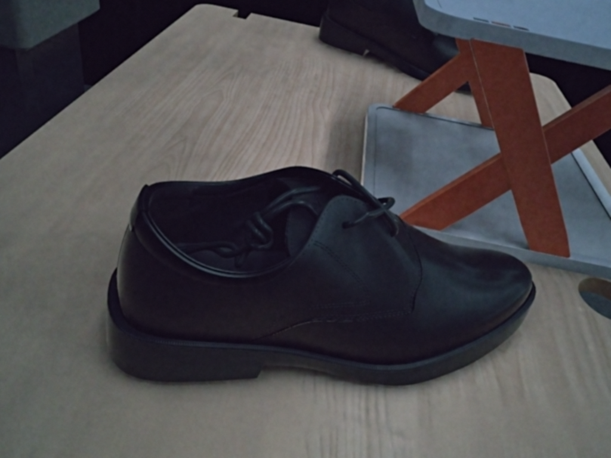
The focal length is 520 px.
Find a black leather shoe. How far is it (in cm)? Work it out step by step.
Pixel: (435, 315)
Opposite edges: (320, 370), (323, 170)
Size in the image = √((323 - 320)² + (370 - 170)²) = 200 px
Real size ≈ 11.5 cm
Depth = focal length · real size / size in the image = 520 · 11.5 / 200 = 29.9 cm
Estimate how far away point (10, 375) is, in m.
0.28
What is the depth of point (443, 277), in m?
0.32
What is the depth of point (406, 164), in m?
0.52
